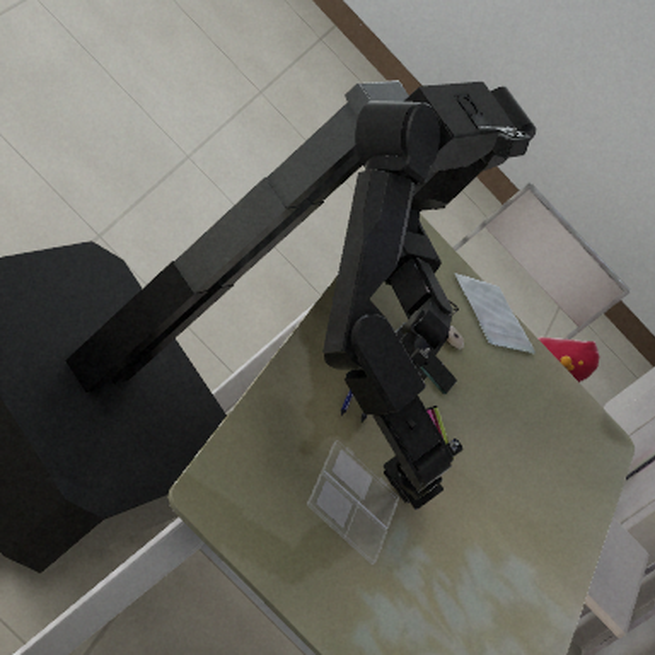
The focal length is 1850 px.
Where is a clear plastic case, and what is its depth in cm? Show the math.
Location: (335, 502)
Opposite edges: (321, 470), (387, 530)
Size in pixels = sqrt((387 - 321)**2 + (530 - 470)**2) = 89 px
Actual size ~ 16.3 cm
Depth = focal length * actual size / size in pixels = 1850 * 16.3 / 89 = 338.8 cm
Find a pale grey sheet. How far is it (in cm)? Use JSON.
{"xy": [497, 307], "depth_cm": 415.3}
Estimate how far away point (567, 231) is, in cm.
469.5
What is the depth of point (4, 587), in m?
3.65
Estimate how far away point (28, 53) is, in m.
4.84
